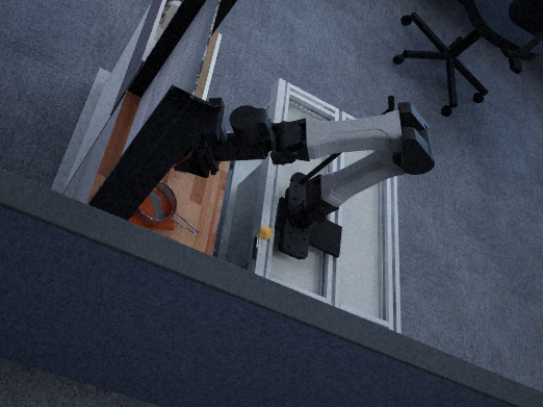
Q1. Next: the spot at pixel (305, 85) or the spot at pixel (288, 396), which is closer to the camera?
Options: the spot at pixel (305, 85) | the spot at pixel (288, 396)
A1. the spot at pixel (288, 396)

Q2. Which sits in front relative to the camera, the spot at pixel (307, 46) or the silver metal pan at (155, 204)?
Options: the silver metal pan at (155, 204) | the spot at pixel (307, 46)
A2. the silver metal pan at (155, 204)

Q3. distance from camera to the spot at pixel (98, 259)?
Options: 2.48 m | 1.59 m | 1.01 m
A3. 1.01 m

